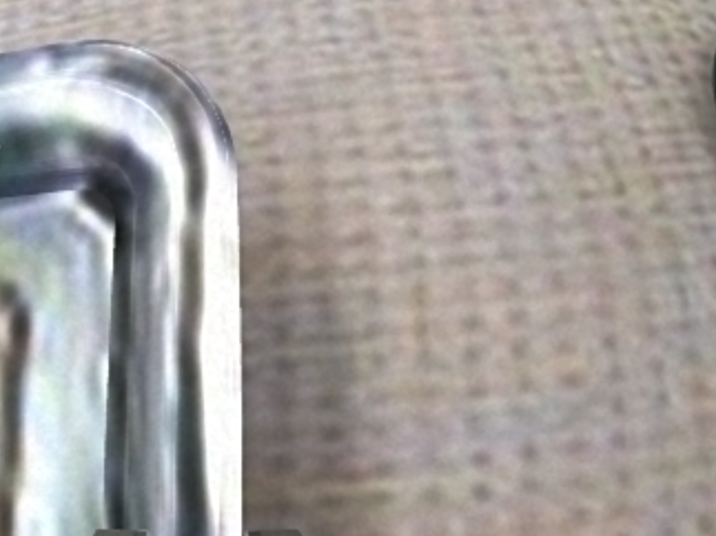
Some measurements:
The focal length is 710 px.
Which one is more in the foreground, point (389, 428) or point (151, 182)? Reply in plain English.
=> The closer one is point (151, 182).
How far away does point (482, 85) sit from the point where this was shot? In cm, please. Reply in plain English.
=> I'd estimate 19.4 centimetres.
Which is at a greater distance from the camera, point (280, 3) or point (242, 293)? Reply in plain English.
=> Point (280, 3) is further.
